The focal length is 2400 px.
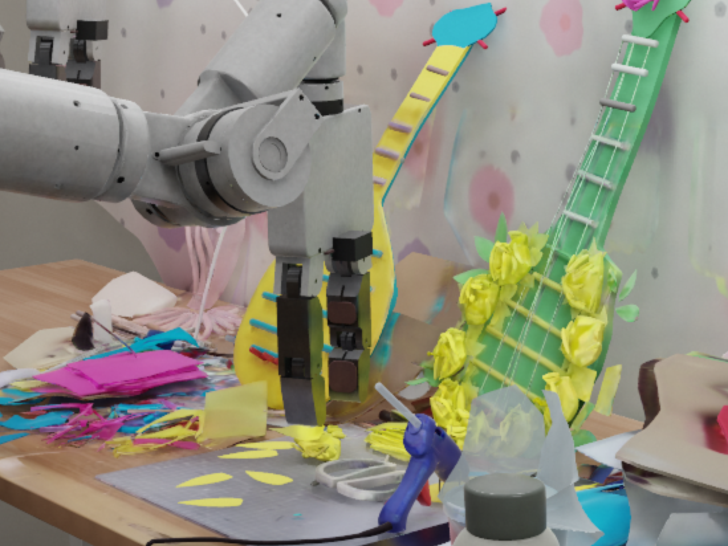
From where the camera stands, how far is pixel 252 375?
255.2 centimetres

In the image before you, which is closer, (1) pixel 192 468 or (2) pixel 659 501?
(2) pixel 659 501

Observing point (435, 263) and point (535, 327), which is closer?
point (535, 327)

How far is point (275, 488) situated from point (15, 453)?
1.001 ft

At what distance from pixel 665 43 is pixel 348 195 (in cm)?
33.9

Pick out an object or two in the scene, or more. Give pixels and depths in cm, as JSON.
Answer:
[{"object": "yellow guitar craft", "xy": [464, 28], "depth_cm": 258.4}, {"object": "white scissors", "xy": [353, 488], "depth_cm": 219.0}, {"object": "small yellow foam flower", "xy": [329, 449], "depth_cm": 232.6}, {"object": "green guitar craft", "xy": [536, 337], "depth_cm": 232.6}]

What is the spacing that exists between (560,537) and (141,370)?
861 mm

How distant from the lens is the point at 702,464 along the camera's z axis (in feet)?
6.093

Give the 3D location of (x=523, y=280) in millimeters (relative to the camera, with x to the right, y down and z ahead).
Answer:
(156, 7, 2356)

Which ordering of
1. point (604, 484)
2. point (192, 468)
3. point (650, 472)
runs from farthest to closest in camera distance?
point (192, 468) > point (604, 484) > point (650, 472)

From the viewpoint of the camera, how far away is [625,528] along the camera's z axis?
75.95 inches

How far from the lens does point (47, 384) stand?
259.0 centimetres

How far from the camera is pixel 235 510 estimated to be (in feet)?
7.143

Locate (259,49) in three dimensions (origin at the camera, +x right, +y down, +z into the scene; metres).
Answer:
(-0.090, -0.193, 2.072)

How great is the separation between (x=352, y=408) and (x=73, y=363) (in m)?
0.328

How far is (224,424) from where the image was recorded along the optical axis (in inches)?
96.02

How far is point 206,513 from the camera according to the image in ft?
7.123

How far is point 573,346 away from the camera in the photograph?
2239 millimetres
